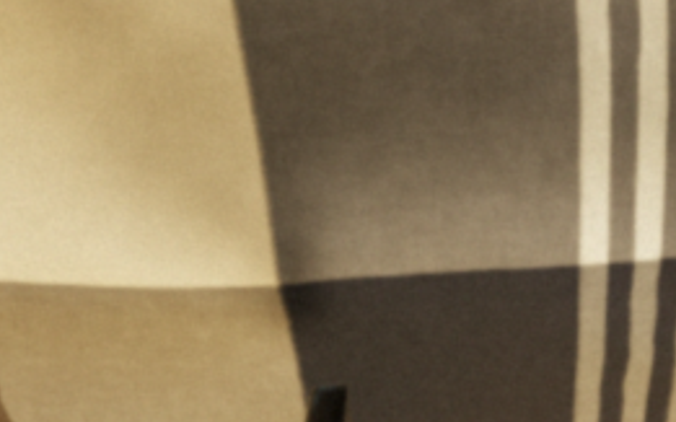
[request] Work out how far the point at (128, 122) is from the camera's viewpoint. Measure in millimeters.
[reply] 171
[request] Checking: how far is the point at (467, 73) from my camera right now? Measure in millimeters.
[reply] 165
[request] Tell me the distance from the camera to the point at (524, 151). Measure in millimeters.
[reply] 170
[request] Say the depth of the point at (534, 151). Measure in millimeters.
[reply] 170
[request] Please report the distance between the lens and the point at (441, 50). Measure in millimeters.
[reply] 164
